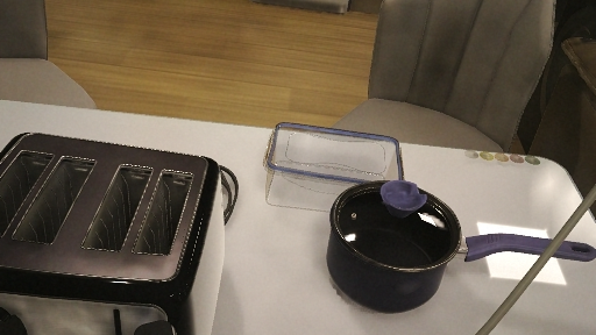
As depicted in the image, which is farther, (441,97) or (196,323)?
(441,97)

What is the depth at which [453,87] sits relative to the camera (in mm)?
1724

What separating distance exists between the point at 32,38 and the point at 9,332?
155.5 cm

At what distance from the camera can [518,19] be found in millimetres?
1572

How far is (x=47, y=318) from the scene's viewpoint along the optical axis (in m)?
0.558

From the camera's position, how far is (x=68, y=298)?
20.99 inches

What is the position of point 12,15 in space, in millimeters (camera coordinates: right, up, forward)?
(-781, 415, 1658)

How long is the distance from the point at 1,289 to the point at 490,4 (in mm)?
1448

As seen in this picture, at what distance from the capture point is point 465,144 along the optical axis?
1.614 meters

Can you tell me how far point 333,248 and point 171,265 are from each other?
0.864 ft

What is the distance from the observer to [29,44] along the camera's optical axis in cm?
170.4

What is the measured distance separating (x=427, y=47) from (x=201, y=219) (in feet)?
4.056

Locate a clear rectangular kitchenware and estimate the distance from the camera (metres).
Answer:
(333, 162), 0.884 metres

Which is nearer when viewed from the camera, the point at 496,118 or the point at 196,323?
the point at 196,323

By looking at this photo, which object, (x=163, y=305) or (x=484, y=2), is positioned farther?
(x=484, y=2)

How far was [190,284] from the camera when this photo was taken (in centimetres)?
55.8

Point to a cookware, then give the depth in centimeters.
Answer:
(417, 241), 72.9 centimeters

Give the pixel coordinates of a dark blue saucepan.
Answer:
(364, 277)

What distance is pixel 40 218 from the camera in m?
0.639

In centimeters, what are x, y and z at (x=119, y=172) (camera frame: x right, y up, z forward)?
(-19.9, -0.6, 67.7)
